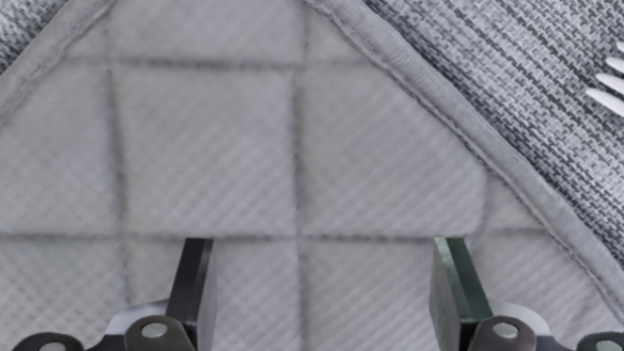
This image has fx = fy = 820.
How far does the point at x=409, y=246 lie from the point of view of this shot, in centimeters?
24.7 centimeters
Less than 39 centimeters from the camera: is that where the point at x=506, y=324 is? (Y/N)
Y
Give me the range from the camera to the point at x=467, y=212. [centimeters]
24.4 centimeters
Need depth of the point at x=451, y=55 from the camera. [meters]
0.239 meters
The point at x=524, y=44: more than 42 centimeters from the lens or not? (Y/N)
N
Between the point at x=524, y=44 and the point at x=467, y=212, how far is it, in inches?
2.0 inches
